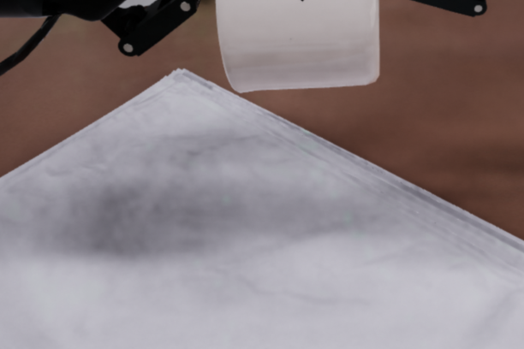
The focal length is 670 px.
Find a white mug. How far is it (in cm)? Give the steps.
Pixel: (271, 32)
Edge pixels: (216, 14), (379, 5)
Apparent size = √((379 − 216)² + (14 − 5)²) = 163 px
Real size ≈ 8.4 cm
Depth = focal length × real size / apparent size = 670 × 8.4 / 163 = 34.5 cm
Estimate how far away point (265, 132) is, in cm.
69.3
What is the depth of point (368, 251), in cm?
57.5
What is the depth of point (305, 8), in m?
0.343
